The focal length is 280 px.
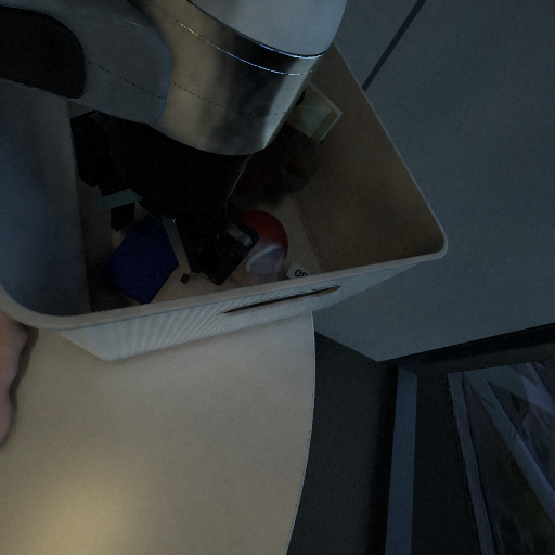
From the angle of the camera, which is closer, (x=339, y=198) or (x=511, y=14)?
(x=339, y=198)

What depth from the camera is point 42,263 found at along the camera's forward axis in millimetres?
151

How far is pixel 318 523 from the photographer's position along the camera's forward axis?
1.216 meters

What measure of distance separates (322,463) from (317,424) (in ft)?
0.547

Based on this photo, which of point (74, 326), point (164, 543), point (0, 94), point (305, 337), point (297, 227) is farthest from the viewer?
point (297, 227)

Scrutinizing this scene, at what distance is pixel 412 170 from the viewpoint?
0.673 m

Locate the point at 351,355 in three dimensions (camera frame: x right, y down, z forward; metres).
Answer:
(0.441, 0.460, 1.638)

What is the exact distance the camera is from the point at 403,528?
127.5 centimetres

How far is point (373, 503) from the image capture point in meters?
1.341

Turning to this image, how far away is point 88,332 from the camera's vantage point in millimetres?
130

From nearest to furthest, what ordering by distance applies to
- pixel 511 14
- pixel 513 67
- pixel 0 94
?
pixel 0 94 → pixel 511 14 → pixel 513 67

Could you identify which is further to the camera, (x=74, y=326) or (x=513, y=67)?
(x=513, y=67)

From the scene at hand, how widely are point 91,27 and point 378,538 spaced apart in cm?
180.0

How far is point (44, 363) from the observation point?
0.224 m

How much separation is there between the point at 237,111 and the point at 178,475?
0.266m

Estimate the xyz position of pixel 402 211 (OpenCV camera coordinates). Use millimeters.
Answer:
(122, -64, 268)

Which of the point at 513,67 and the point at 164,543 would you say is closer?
the point at 164,543

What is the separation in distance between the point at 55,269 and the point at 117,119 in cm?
10.3

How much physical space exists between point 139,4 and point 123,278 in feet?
0.722

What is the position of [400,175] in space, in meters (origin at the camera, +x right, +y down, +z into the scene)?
(0.119, -0.099, 0.266)

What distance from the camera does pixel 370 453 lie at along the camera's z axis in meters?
1.436

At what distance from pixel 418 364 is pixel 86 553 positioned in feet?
5.462

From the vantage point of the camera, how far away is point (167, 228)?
0.196 metres
